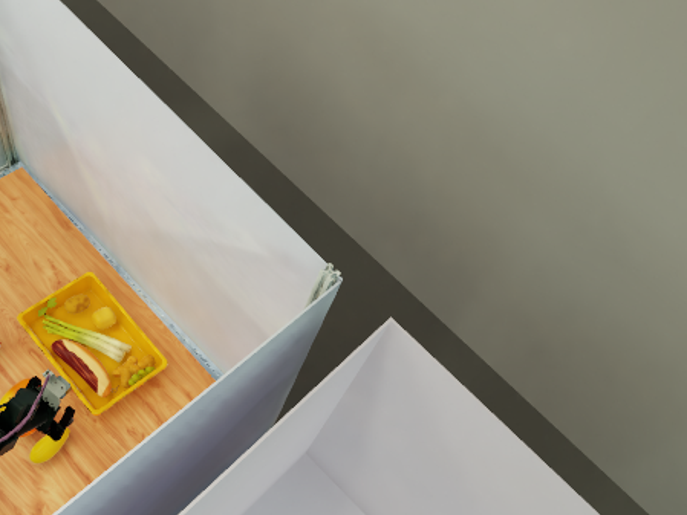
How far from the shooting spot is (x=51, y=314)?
7.439ft

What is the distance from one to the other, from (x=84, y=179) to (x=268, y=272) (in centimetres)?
80.5

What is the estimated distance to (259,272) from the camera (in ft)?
5.676

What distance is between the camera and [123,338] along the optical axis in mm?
2279

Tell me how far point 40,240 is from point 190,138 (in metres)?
1.021

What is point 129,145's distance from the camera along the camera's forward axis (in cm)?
183.9

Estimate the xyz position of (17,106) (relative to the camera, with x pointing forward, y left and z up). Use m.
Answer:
(2.249, 0.954, 0.441)

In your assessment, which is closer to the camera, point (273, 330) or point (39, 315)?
point (273, 330)

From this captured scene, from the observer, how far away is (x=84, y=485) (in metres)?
2.056

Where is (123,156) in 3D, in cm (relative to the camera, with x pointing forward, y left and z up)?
(190.3, 54.7, 24.8)

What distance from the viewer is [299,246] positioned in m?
1.530

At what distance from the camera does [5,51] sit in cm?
206.3

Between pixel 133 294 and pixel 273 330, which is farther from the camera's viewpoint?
pixel 133 294

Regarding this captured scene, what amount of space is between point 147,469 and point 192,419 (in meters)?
0.138

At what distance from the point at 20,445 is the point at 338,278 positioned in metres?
1.147

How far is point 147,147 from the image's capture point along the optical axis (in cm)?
177.0

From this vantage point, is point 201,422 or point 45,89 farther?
point 45,89
